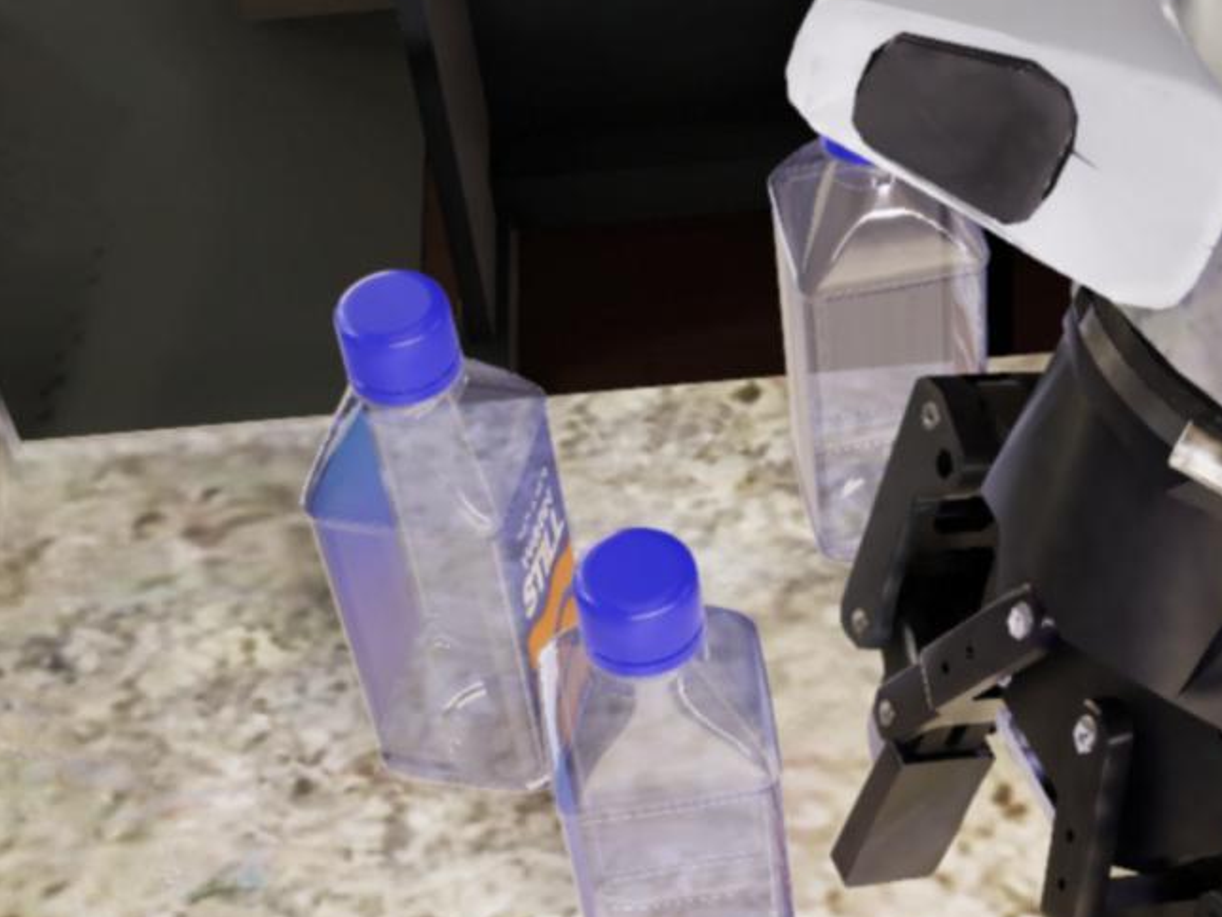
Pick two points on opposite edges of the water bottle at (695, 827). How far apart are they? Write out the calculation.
True size ≈ 5.7 cm
Edge pixels: (565, 847), (783, 815)
Size in pixels = √((783 - 565)² + (847 - 815)²) = 220 px
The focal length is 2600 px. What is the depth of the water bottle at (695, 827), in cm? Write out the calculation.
Depth = focal length × true size / size in pixels = 2600 × 5.7 / 220 = 67.4 cm
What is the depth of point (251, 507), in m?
0.909
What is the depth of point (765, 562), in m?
0.880
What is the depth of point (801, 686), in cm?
84.6
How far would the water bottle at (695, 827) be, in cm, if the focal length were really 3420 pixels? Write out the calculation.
Depth = focal length × true size / size in pixels = 3420 × 5.7 / 220 = 88.6 cm
